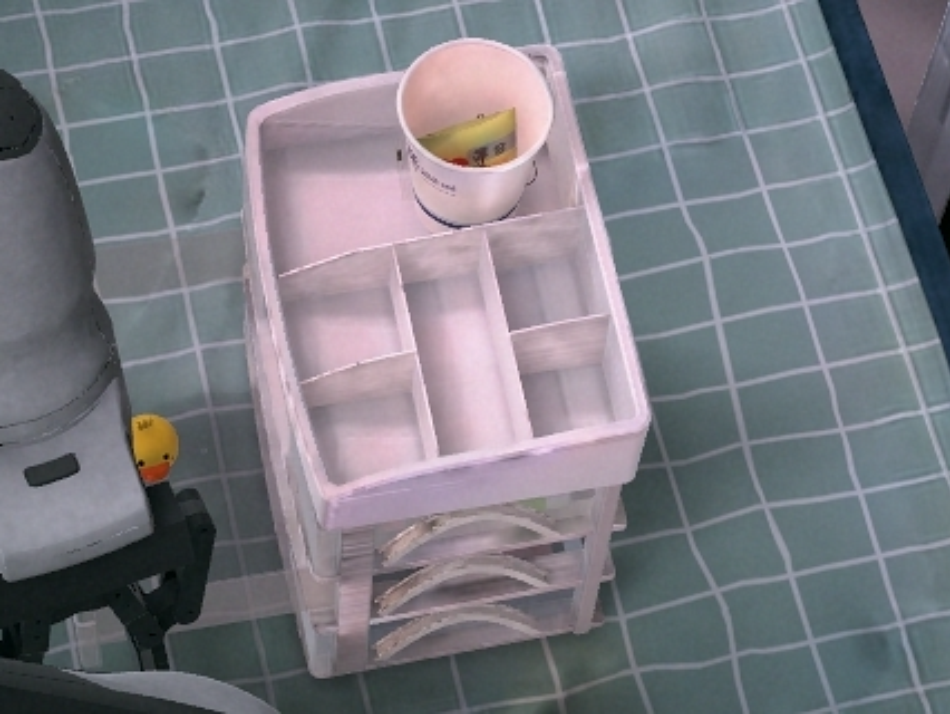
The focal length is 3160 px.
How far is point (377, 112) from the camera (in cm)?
157.5
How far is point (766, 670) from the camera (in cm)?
167.9
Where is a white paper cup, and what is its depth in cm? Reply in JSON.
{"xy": [467, 70], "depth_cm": 153.3}
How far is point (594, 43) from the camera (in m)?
1.855
